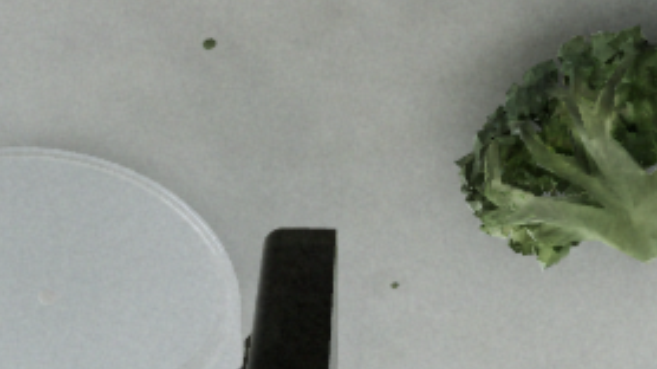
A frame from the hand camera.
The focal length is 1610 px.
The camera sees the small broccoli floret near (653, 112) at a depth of 0.206 meters.
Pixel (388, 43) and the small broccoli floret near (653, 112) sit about 0.037 meters from each other.
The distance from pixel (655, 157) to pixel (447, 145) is 0.031 meters.
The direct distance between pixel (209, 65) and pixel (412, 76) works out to 0.028 meters.
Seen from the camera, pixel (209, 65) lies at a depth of 0.222 meters.
